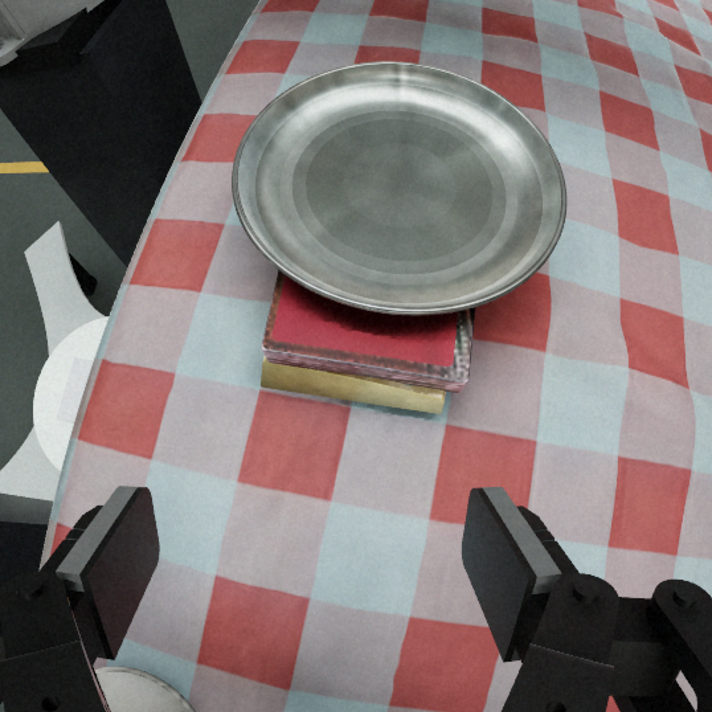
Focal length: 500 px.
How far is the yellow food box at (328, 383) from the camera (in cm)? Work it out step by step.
Real size ≈ 7.4 cm
Endpoints: (262, 371), (443, 406)
Size in pixels = sqrt((443 - 262)^2 + (406 - 371)^2) = 184 px
Depth = focal length * real size / size in pixels = 500 * 7.4 / 184 = 20.1 cm
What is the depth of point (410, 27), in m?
0.28
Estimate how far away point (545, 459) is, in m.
0.20
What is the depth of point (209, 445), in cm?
20.7
